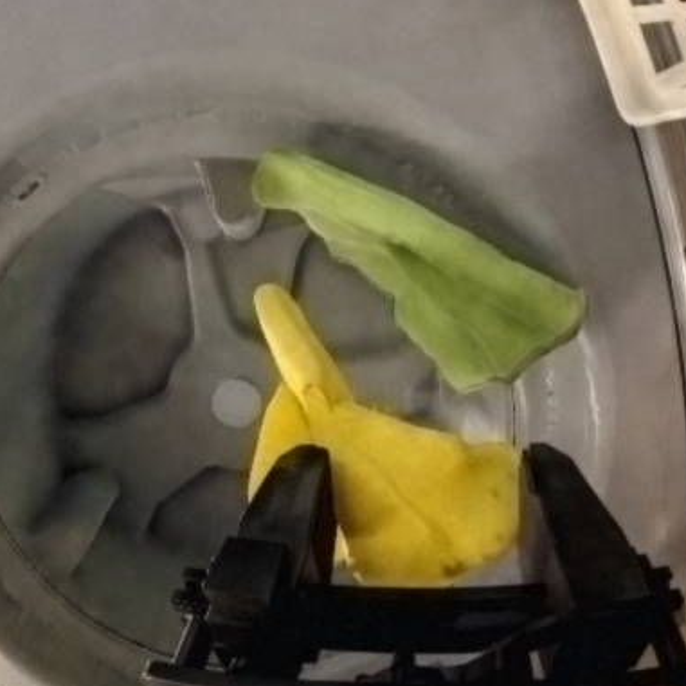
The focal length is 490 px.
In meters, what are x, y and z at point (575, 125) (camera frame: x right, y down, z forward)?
(0.073, -0.071, 0.132)

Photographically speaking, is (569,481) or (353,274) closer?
(569,481)

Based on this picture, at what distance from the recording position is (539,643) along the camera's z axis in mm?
63

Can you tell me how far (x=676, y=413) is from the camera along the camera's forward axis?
16.5 centimetres

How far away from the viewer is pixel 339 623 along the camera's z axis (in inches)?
3.07

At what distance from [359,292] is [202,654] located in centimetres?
20.4

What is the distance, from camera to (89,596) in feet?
0.633

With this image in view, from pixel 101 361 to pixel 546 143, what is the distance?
0.779 ft

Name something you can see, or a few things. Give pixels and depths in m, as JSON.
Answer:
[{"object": "green cloth", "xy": [438, 281], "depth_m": 0.157}, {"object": "yellow cloth", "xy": [451, 496], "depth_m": 0.107}]

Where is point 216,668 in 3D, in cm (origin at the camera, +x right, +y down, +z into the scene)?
(-6.7, 15.7, 19.5)

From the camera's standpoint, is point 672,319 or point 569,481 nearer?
point 569,481

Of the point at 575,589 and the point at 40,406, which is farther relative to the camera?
the point at 40,406

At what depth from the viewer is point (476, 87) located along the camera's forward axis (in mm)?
126

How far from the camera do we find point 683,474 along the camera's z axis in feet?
0.572

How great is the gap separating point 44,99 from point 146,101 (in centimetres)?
3.2

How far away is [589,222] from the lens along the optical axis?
141 mm

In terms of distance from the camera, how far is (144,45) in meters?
0.110

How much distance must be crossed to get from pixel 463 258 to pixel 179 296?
170mm
